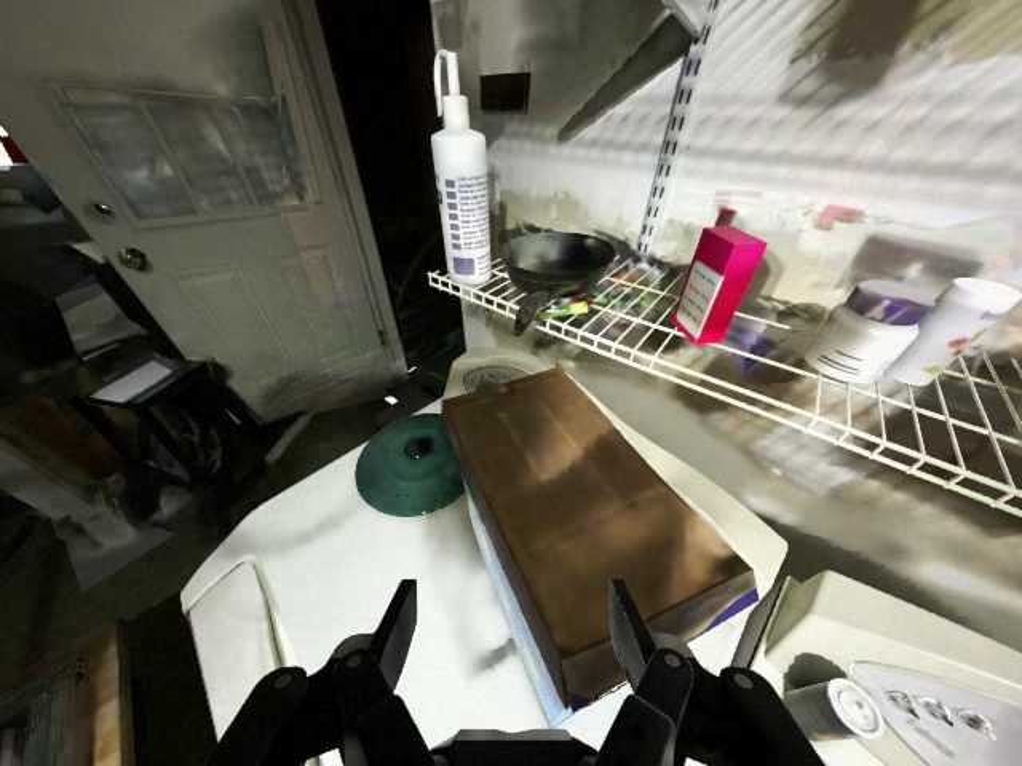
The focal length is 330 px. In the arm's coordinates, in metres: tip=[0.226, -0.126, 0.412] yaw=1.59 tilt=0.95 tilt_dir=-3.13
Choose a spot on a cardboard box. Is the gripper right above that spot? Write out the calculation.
Cardboard box: pixel (580, 508)
Spot straight below the gripper: (510, 692)
Gap right in the image ≈ 0.057 m
Gap up in the image ≈ 0.080 m
Image right, in the arm's axes = (cos(yaw), sin(yaw)) = (cos(1.59), sin(1.59)) = (-0.019, 1.000)
Image up, in the arm's axes = (-sin(yaw), cos(yaw)) = (-1.000, -0.019)
Move = gap right × image right + gap up × image up = 0.057 × (-0.019, 1.000) + 0.080 × (-1.000, -0.019) = (-0.081, 0.055) m
Target = tip + move = (0.226, -0.126) + (-0.081, 0.055) = (0.145, -0.071) m
Distance to move = √((-0.081)² + 0.055²) = 0.098 m
Lined up (within 0.02 m)? 0.098 ≥ 0.02, so no
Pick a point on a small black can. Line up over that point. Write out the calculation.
Small black can: pixel (842, 710)
Spot straight below the gripper: (510, 692)
Gap right in the image ≈ 0.333 m
Gap up in the image ≈ -0.023 m
Image right, in the arm's axes = (cos(yaw), sin(yaw)) = (cos(1.59), sin(1.59)) = (-0.019, 1.000)
Image up, in the arm's axes = (-sin(yaw), cos(yaw)) = (-1.000, -0.019)
Move = gap right × image right + gap up × image up = 0.333 × (-0.019, 1.000) + (-0.023) × (-1.000, -0.019) = (0.017, 0.333) m
Target = tip + move = (0.226, -0.126) + (0.017, 0.333) = (0.243, 0.207) m
Distance to move = √(0.017² + 0.333²) = 0.333 m
Lined up to begin with (within 0.02 m)? 0.333 ≥ 0.02, so no
